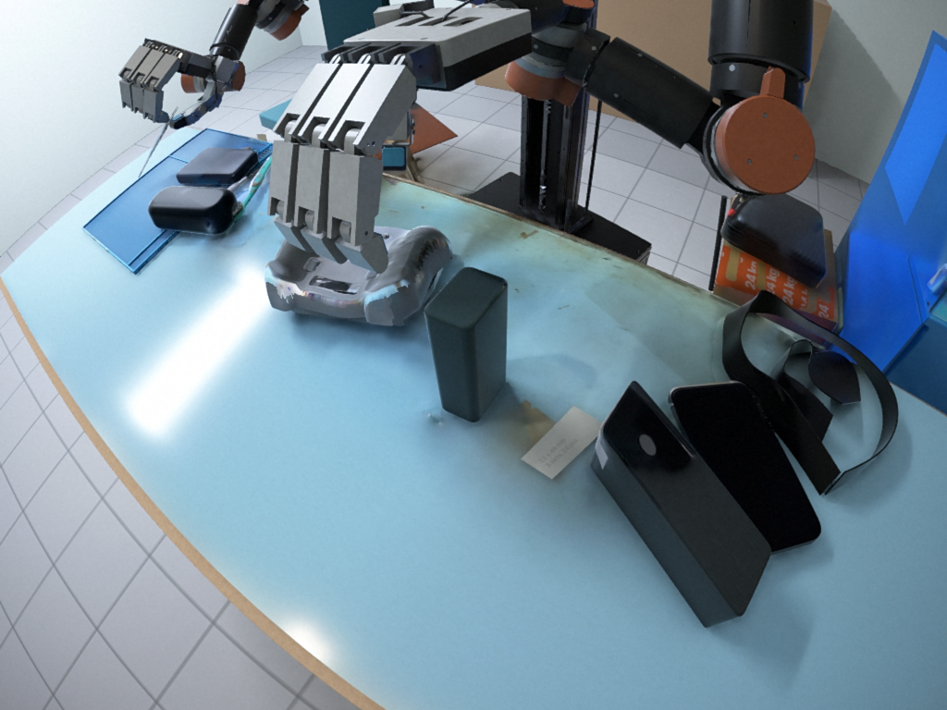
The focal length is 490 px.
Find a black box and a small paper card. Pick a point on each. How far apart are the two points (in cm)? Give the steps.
Black box: pixel (697, 583), depth ~ 26.4 cm
Small paper card: pixel (556, 452), depth ~ 36.5 cm
Gap across the image ~ 10.5 cm
Depth gap = 36.5 - 26.4 = 10.1 cm
Total distance = sqrt(gap across the image**2 + depth gap**2) = sqrt(10.5**2 + 10.1**2) = 14.6 cm
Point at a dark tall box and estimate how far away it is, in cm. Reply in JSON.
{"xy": [470, 301], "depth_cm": 29.9}
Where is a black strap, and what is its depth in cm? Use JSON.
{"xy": [805, 423], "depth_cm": 33.4}
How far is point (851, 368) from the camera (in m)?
0.393
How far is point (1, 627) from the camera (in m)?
0.902
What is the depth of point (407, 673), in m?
0.273
